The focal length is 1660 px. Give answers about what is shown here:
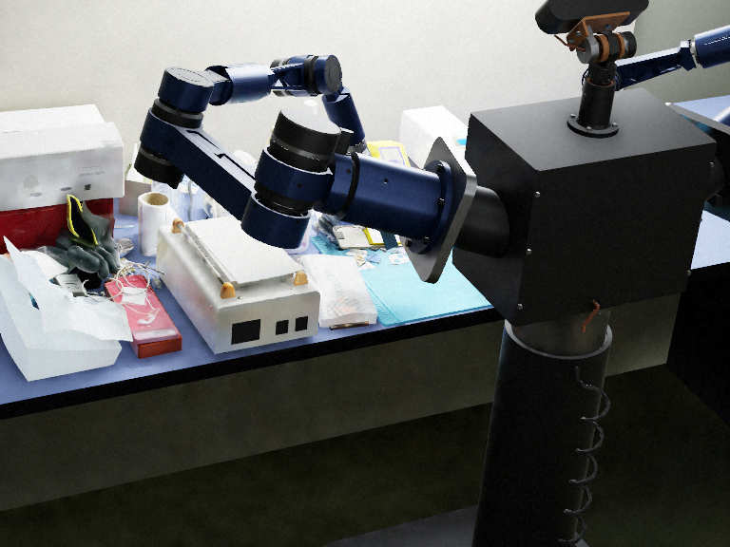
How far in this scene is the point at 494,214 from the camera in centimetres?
223.1

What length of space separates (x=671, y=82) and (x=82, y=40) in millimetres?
1384

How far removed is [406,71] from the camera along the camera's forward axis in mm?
3358

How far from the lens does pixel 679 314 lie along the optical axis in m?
4.08

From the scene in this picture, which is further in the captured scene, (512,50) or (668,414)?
(668,414)

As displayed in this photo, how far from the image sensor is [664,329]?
13.490ft

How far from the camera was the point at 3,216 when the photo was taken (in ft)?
9.25

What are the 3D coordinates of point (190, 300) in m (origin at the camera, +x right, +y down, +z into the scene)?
(-0.290, 0.045, 2.766)

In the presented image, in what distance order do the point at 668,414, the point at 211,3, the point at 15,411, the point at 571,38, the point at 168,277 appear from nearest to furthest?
the point at 571,38, the point at 15,411, the point at 168,277, the point at 211,3, the point at 668,414

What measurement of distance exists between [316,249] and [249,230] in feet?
2.85

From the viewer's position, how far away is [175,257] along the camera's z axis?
2.80 metres

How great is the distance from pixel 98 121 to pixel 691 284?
5.445 feet

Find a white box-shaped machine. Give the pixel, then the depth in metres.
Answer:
(207, 309), 2.697 metres

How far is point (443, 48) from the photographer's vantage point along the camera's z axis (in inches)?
132.69

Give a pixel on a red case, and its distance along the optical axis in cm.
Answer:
(161, 329), 270.9 cm

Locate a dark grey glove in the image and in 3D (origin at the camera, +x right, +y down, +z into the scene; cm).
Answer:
(89, 235), at (-47.1, -6.6, 284.9)

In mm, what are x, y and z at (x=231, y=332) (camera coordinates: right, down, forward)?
(-216, 96, 2690)

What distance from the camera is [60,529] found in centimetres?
345.0

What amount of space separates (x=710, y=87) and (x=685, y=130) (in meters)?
1.53

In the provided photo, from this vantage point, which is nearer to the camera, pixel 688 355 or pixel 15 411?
pixel 15 411
